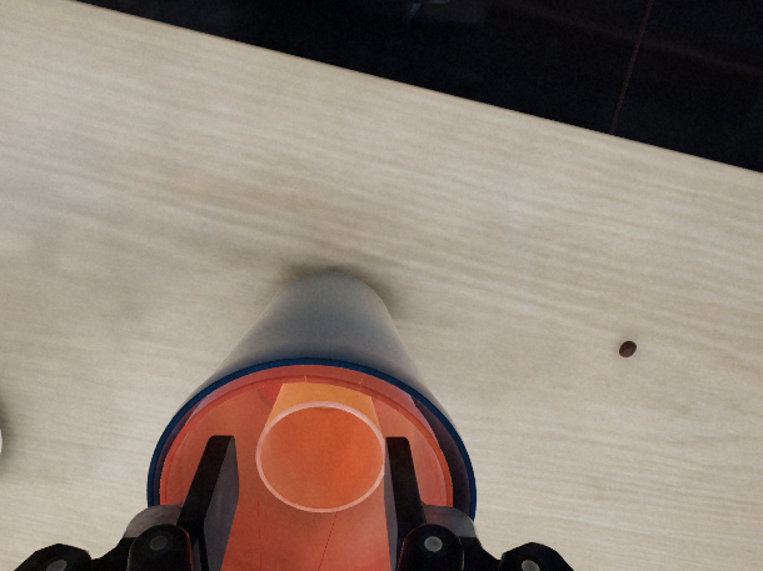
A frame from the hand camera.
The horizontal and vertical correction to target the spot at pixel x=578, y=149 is 108 mm to the right and 82 mm up.
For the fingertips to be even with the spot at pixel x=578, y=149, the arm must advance 98 mm.
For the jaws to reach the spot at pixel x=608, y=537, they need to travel 153 mm to the right, 122 mm down and 96 mm forward.
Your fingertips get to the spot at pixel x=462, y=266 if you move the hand 63 mm to the right, 31 mm up and 98 mm forward.
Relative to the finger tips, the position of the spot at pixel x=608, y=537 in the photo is lower.
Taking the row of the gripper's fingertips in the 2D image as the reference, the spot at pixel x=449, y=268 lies above it.
